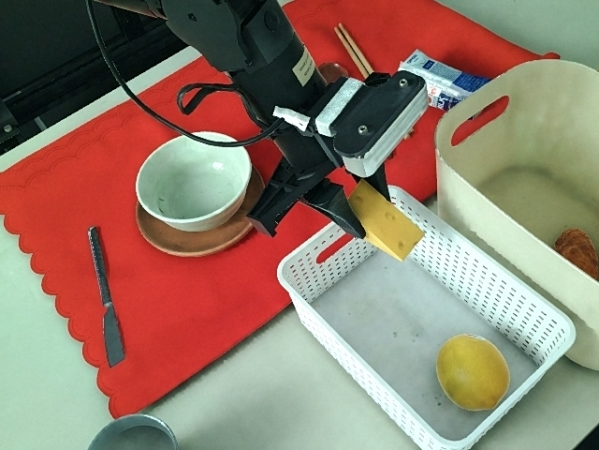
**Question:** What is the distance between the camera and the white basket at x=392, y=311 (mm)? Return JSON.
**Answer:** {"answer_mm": 608}

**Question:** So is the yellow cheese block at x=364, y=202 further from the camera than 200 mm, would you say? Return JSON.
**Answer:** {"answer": true}

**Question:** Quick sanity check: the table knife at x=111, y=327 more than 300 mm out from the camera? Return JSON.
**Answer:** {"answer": true}

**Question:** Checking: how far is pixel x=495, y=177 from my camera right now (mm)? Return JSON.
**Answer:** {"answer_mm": 686}

